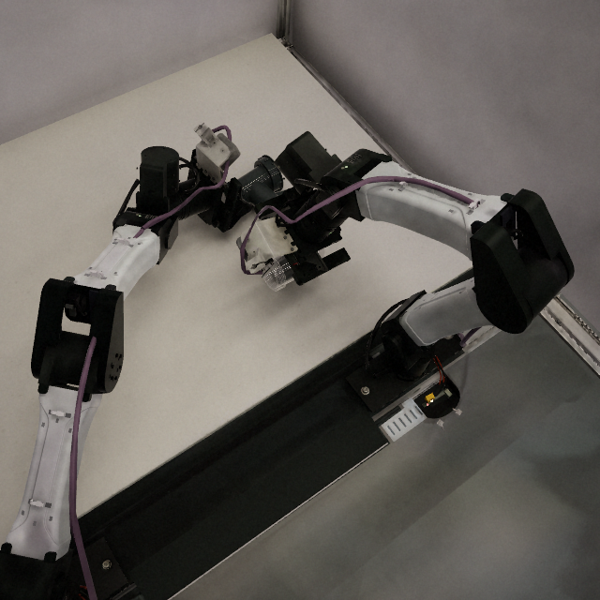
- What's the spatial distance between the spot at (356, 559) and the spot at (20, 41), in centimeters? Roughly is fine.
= 99
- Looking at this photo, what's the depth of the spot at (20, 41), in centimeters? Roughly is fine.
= 110
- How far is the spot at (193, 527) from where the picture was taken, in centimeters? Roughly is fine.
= 92
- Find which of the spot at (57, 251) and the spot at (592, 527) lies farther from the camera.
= spot at (57, 251)
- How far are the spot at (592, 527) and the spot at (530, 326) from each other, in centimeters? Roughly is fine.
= 33
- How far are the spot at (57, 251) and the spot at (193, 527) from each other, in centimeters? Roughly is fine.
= 53
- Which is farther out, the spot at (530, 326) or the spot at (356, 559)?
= spot at (530, 326)
